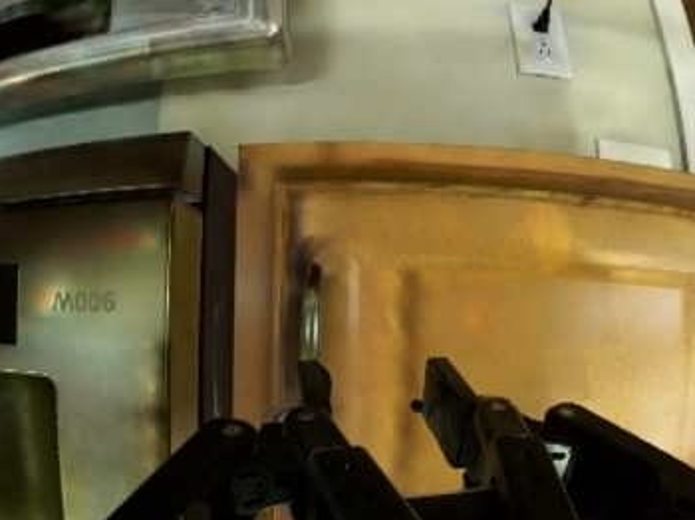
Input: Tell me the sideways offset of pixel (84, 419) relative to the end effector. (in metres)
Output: Approximately 0.131 m left.
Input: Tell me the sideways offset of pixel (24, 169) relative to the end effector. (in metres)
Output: Approximately 0.181 m left.
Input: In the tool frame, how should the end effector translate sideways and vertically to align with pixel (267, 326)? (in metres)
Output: Go 0.038 m left and 0.029 m down.
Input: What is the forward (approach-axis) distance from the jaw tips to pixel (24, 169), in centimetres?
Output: That'd be 12.5 cm.
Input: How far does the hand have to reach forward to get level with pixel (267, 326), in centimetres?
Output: 15.1 cm in the pointing direction.
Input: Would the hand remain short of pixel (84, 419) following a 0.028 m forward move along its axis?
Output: Yes.
